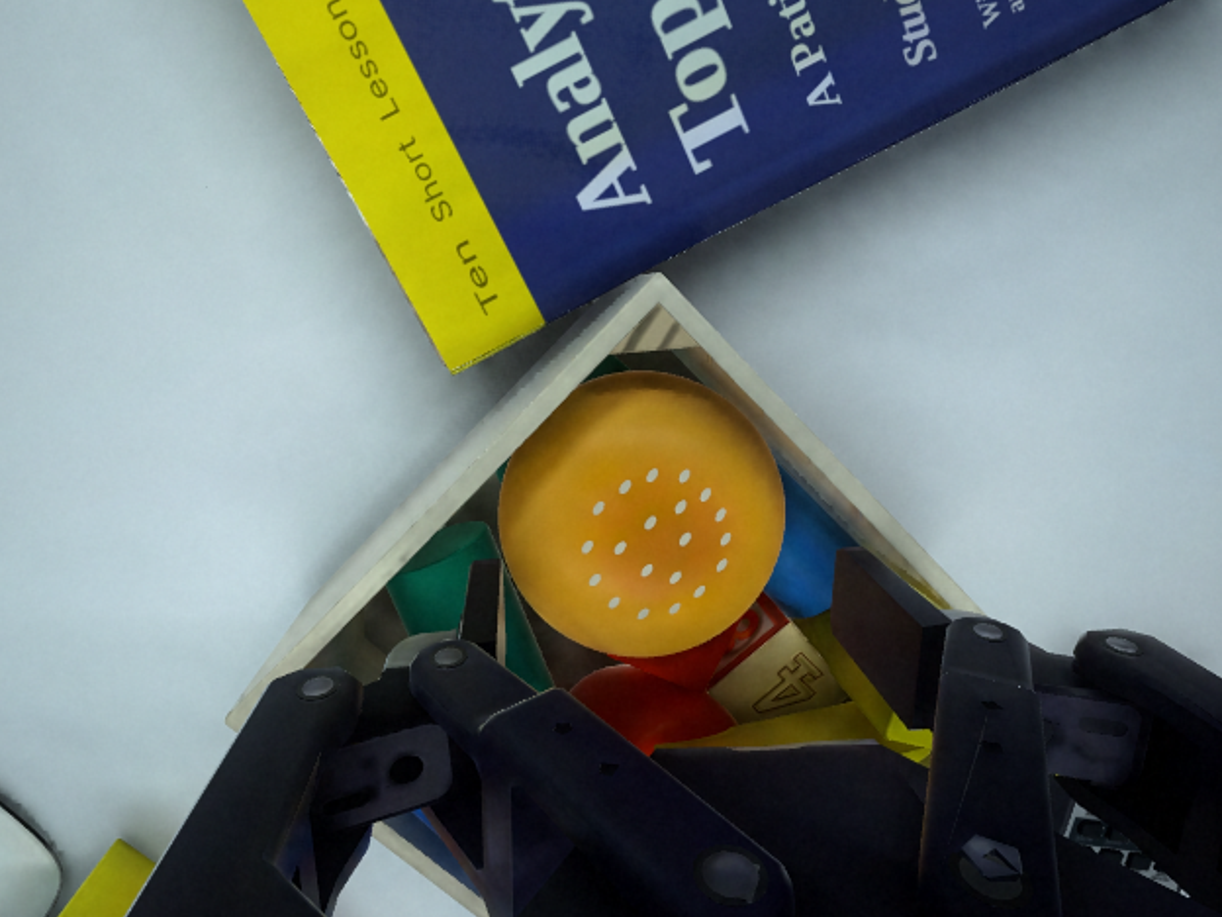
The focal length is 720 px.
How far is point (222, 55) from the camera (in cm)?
18.5
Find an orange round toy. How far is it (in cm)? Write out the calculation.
Position in the image: (639, 490)
Edges: (542, 618), (745, 415)
Apparent span = √((745 − 542)² + (618 − 415)²) = 287 px
Real span ≈ 6.8 cm
Distance from the camera = focal length × real span ÷ apparent span = 720 × 6.8 ÷ 287 = 17.1 cm
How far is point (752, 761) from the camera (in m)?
0.093
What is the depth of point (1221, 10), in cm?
20.5
